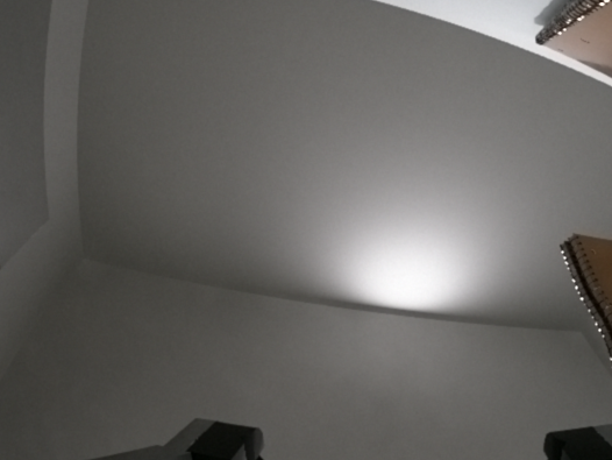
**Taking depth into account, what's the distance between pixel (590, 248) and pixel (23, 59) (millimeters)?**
1915mm.

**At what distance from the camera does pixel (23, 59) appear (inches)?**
55.0in.

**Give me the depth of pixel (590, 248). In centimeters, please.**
38.1cm.

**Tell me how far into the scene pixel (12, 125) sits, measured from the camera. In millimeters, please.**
1450mm.

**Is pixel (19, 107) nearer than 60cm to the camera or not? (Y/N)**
N.

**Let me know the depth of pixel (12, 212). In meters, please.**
1.576m.

